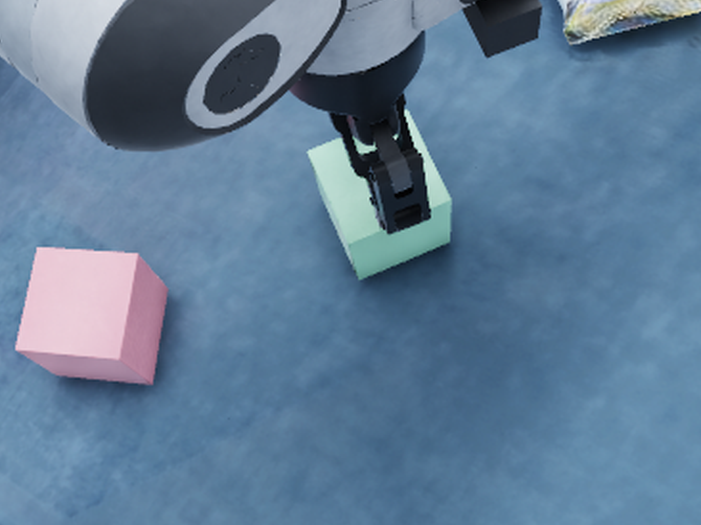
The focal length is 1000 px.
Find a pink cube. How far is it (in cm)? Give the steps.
Pixel: (69, 297)
Edge pixels: (24, 302), (162, 325)
Apparent size = sqrt((162 - 24)**2 + (325 - 302)**2) = 140 px
Real size ~ 9.6 cm
Depth = focal length * real size / apparent size = 1000 * 9.6 / 140 = 68.6 cm
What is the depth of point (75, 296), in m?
0.641
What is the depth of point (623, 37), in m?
0.717
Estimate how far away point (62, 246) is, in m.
0.733
